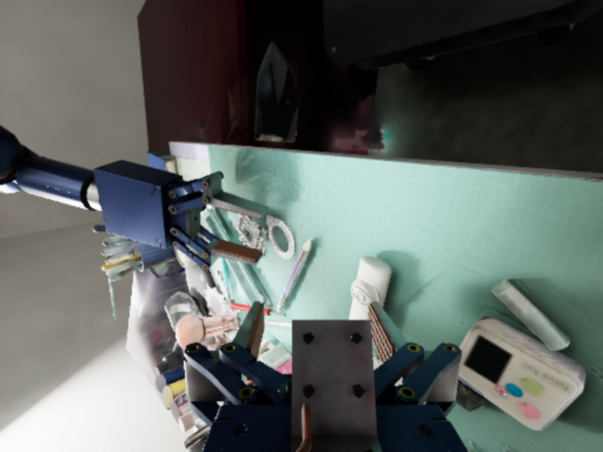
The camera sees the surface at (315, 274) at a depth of 0.290 metres.
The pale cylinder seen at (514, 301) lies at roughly 0.153 metres from the camera.
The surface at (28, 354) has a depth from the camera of 0.749 metres.
